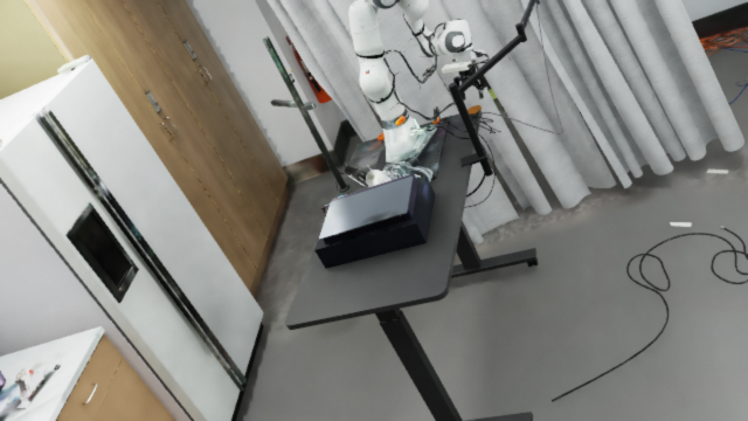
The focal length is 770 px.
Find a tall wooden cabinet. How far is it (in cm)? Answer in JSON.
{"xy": [210, 118], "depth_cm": 456.2}
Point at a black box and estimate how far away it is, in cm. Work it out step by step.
Pixel: (338, 249)
Edge pixels: (327, 268), (434, 202)
Size in the image = √((434 − 327)² + (268 − 202)²) = 126 px
True size ≈ 46.4 cm
Depth = focal length × true size ÷ size in the image = 770 × 46.4 ÷ 126 = 283.6 cm
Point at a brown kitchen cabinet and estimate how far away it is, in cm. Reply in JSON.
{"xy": [91, 392], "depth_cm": 300.6}
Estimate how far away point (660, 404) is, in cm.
279.7
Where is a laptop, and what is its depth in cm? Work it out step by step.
Pixel: (390, 197)
Edge pixels: (323, 224), (415, 195)
Size in the image = √((415 − 323)² + (224 − 195)²) = 96 px
True size ≈ 35.1 cm
Depth = focal length × true size ÷ size in the image = 770 × 35.1 ÷ 96 = 281.5 cm
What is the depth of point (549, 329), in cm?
332.4
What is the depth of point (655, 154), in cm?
362.8
